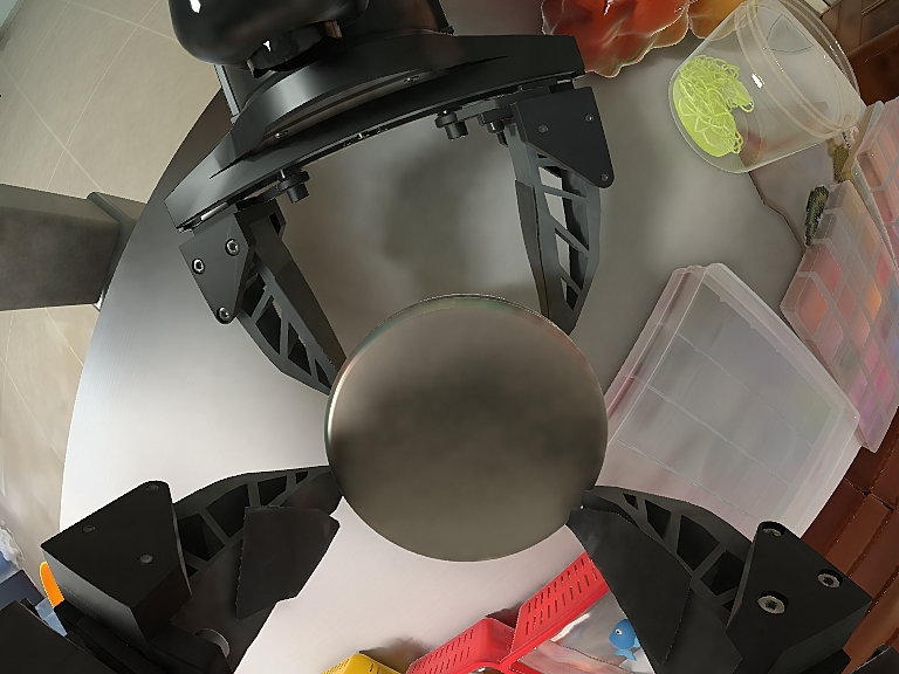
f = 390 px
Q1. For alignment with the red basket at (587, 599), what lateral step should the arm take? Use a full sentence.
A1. For the fingers to line up with the red basket at (587, 599), the hand should shift 6.7 cm to the right.

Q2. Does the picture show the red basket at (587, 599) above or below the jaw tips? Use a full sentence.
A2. The red basket at (587, 599) appears below the jaw tips in the picture.

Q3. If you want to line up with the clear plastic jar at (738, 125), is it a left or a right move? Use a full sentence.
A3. Relative to my fingers, the clear plastic jar at (738, 125) is on my right.

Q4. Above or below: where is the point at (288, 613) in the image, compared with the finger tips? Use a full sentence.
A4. In the image, the point at (288, 613) is below the finger tips.

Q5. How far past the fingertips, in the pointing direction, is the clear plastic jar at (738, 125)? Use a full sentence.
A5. Counting only the direction the gripper points, the clear plastic jar at (738, 125) is ahead of the jaw tips by 4.8 cm.

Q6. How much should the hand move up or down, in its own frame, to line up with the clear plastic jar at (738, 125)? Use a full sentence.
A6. In the gripper's own frame, the vertical correction needed to align with the clear plastic jar at (738, 125) is 15.7 cm up.

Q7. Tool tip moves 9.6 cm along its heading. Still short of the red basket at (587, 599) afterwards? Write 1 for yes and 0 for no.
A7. 0

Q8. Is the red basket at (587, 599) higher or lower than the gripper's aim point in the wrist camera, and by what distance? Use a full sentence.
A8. The vertical component of the red basket at (587, 599)'s offset from the gripper axis, in the wrist image, is 9.1 cm down.

